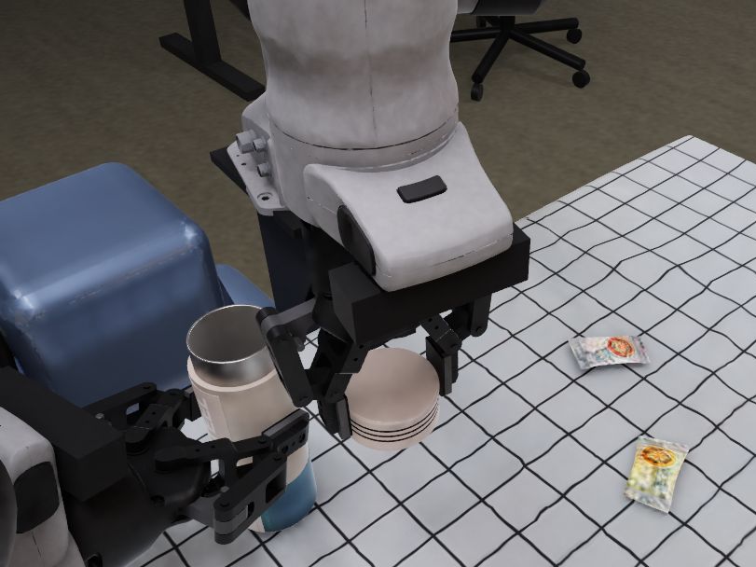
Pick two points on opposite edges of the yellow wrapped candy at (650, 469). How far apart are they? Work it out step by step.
Actual size ~ 3.3 cm
Edges: (633, 464), (676, 478)
Apparent size = sqrt((676 - 633)**2 + (478 - 464)**2) = 45 px
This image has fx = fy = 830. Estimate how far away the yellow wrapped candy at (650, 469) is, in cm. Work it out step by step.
Depth = focal length * actual size / apparent size = 830 * 3.3 / 45 = 60.9 cm
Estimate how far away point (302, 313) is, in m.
0.439
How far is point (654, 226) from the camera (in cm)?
89.0
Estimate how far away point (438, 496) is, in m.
0.619
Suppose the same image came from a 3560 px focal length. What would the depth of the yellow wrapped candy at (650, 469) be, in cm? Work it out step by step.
Depth = focal length * actual size / apparent size = 3560 * 3.3 / 45 = 261.1 cm
